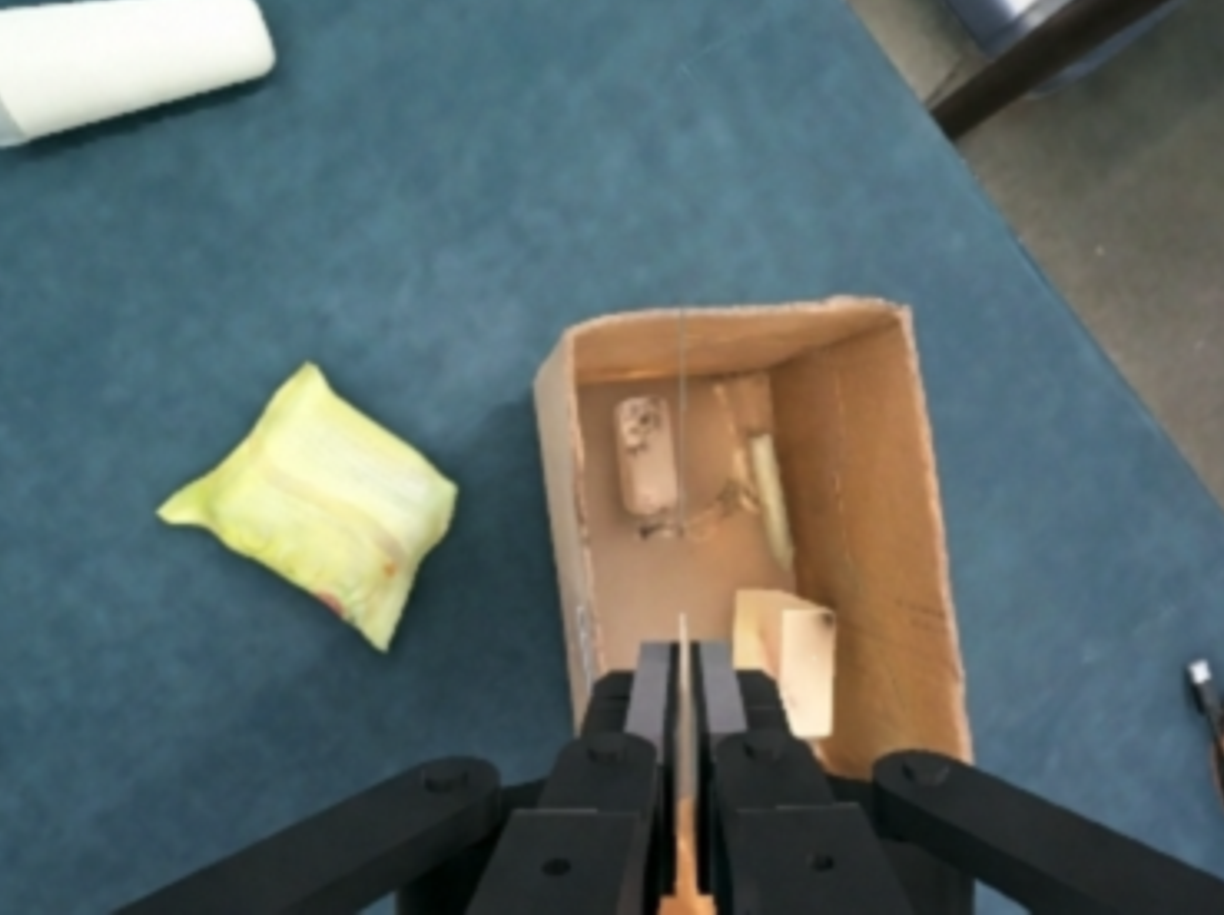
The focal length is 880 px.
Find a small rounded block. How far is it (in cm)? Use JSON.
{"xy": [641, 422], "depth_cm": 43.0}
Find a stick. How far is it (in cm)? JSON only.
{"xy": [774, 515], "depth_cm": 46.6}
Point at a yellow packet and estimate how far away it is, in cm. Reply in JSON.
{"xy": [379, 512], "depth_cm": 40.2}
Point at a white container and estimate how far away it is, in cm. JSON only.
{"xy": [144, 38], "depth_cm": 38.1}
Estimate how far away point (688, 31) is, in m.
0.49
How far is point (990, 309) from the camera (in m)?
0.53
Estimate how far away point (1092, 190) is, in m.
1.47
